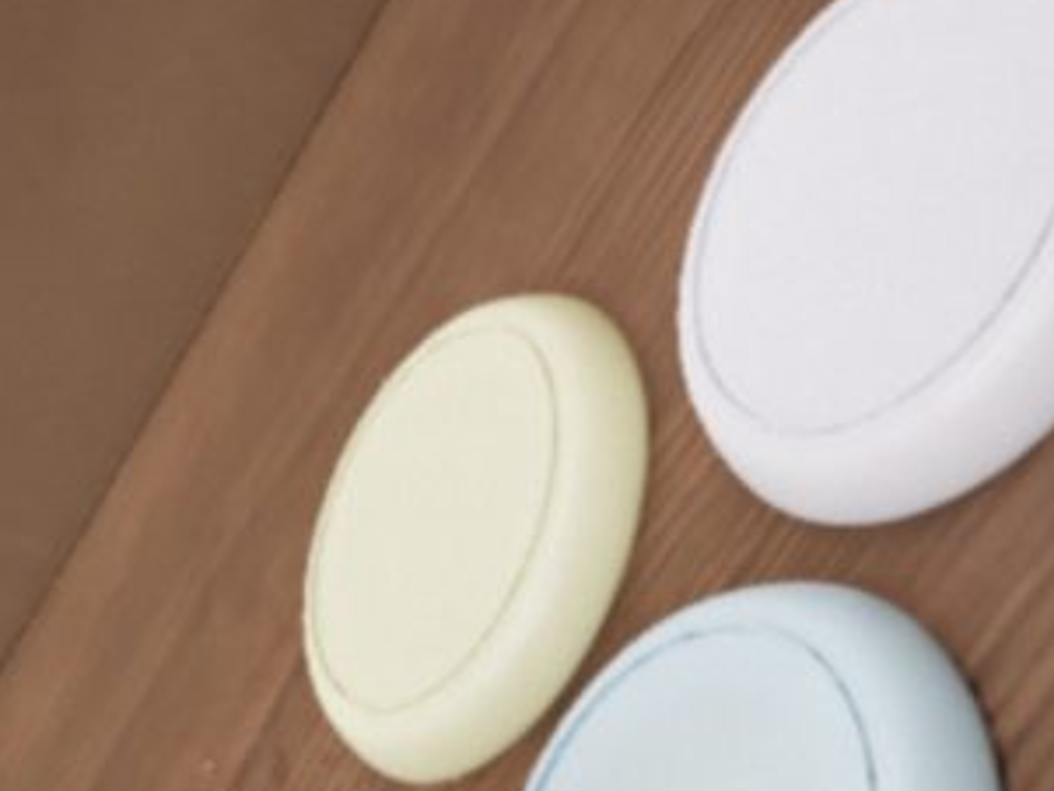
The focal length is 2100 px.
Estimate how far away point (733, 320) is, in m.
0.629
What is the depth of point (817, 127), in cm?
62.6
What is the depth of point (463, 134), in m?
0.864
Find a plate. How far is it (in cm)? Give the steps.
Position in the image: (404, 617)
Endpoints: (362, 759), (589, 304)
Apparent span = √((589 − 362)² + (759 − 304)²) = 508 px
Actual span ≈ 17.7 cm
Depth = focal length × actual span / apparent span = 2100 × 17.7 / 508 = 73.2 cm
